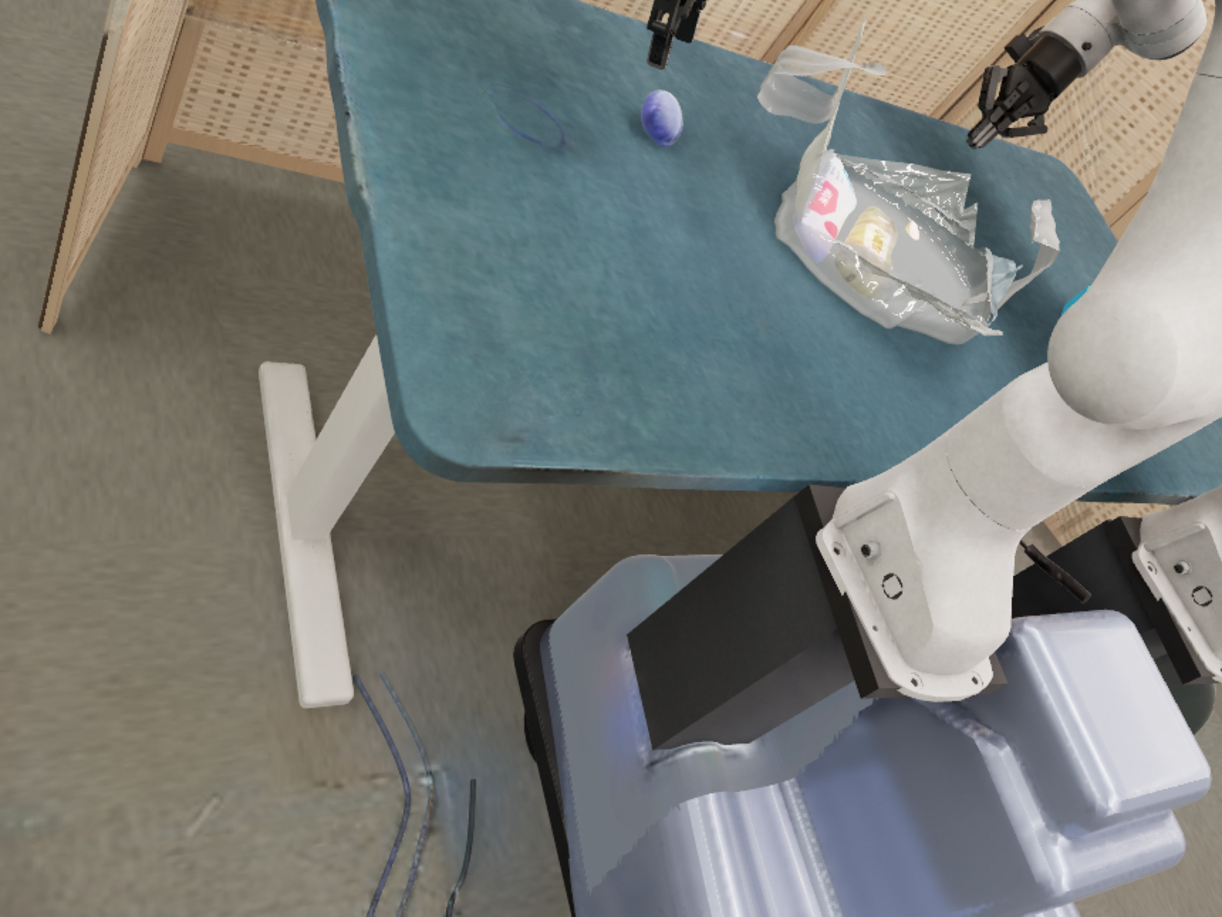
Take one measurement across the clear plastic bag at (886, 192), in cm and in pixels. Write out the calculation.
Actual size ≈ 42.5 cm
Endpoints: (768, 73), (1000, 306)
Size in pixels = √((1000 − 768)² + (306 − 73)²) = 329 px
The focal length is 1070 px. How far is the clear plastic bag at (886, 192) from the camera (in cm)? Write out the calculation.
Distance = focal length × actual size ÷ size in pixels = 1070 × 42.5 ÷ 329 = 138.2 cm
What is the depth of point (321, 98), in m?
1.80
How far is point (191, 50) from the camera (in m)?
1.67
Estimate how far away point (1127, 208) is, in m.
2.24
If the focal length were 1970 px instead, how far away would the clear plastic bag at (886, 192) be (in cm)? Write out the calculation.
Distance = focal length × actual size ÷ size in pixels = 1970 × 42.5 ÷ 329 = 254.5 cm
